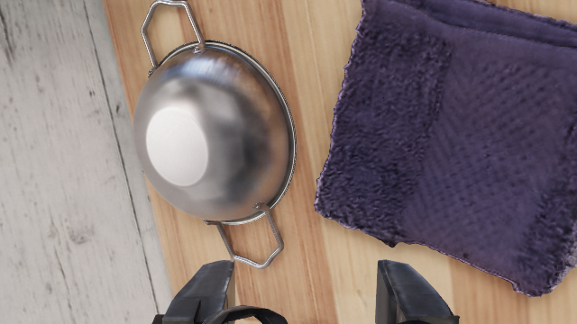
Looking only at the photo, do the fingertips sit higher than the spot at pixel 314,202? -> no
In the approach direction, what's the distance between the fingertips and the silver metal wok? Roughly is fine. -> 0.06m
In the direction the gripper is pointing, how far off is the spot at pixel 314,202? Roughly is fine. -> 0.06m
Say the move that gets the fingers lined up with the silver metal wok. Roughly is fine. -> left 0.04m, up 0.04m
